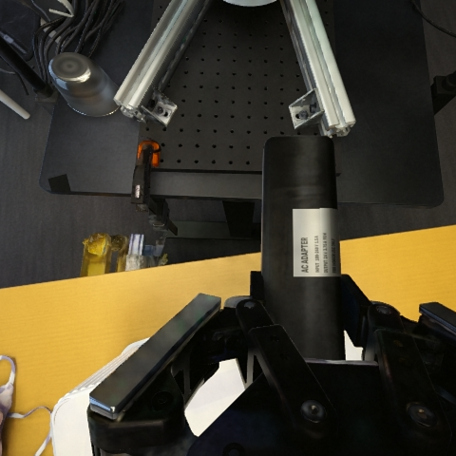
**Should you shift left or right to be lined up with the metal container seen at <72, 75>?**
left

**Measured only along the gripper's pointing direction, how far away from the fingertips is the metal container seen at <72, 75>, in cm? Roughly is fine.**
28cm

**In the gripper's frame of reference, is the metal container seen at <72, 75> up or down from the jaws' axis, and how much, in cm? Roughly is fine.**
up 18cm

